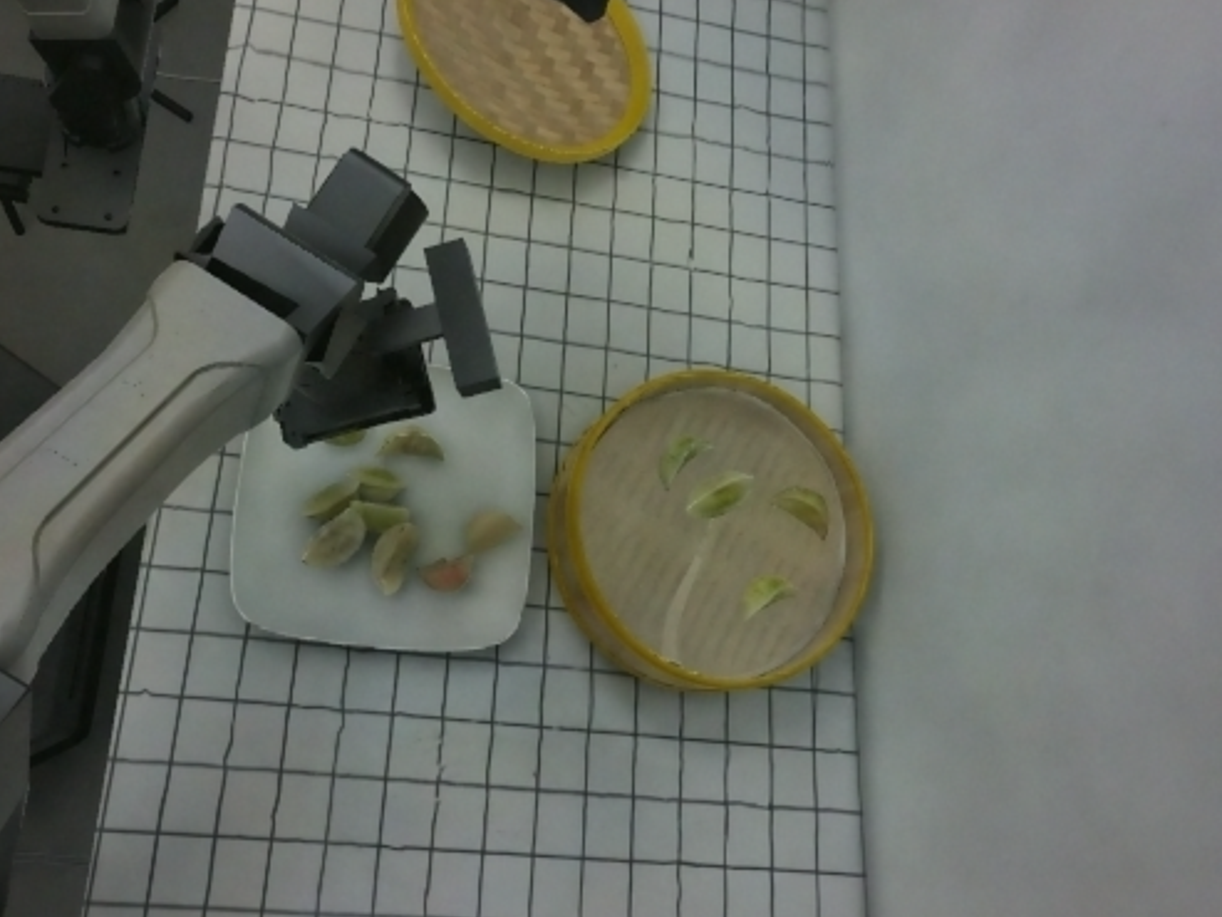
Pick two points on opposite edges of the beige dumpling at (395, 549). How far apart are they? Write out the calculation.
Actual span ≈ 5.6 cm
Opposite edges: (379, 589), (406, 523)
Span in pixels = √((406 − 379)² + (589 − 523)²) = 71 px
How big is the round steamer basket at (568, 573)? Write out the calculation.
Actual span ≈ 26.9 cm
Opposite edges: (547, 531), (872, 531)
Span in pixels = 872 − 547 = 325 px
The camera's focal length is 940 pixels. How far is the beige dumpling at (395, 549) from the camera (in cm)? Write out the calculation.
Depth = focal length × actual span / span in pixels = 940 × 5.6 / 71 = 74.1 cm
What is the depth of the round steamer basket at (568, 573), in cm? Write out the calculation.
Depth = focal length × actual span / span in pixels = 940 × 26.9 / 325 = 77.8 cm
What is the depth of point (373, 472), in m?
0.756
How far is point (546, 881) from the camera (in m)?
0.717
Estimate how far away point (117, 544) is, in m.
0.358
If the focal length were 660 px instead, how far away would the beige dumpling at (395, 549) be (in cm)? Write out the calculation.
Depth = focal length × actual span / span in pixels = 660 × 5.6 / 71 = 52.1 cm
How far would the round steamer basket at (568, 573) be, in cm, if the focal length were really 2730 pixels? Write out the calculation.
Depth = focal length × actual span / span in pixels = 2730 × 26.9 / 325 = 226.0 cm
